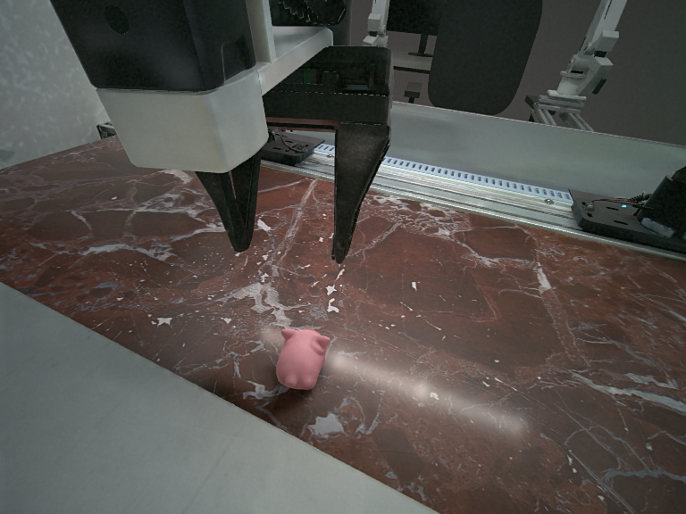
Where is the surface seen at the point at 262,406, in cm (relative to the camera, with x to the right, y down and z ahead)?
(-5.3, 9.9, 20.9)

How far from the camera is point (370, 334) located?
0.856ft

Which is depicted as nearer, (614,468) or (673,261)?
(614,468)

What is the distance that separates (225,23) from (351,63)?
0.227 ft

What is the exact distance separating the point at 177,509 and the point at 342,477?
6.0 cm

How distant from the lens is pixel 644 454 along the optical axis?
20.1 cm

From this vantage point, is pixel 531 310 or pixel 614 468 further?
pixel 531 310

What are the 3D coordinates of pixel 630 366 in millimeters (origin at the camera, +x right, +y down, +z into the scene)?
(231, 88, 254)

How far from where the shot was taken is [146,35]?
64 millimetres

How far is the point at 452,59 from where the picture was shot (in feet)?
5.34

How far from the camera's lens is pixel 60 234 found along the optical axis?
33.8 centimetres

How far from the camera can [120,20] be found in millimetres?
63

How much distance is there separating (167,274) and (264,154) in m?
0.29

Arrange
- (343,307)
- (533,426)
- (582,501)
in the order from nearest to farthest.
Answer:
(582,501)
(533,426)
(343,307)

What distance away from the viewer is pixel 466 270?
1.100ft

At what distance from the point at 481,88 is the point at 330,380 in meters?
1.88

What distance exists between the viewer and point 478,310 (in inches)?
11.42
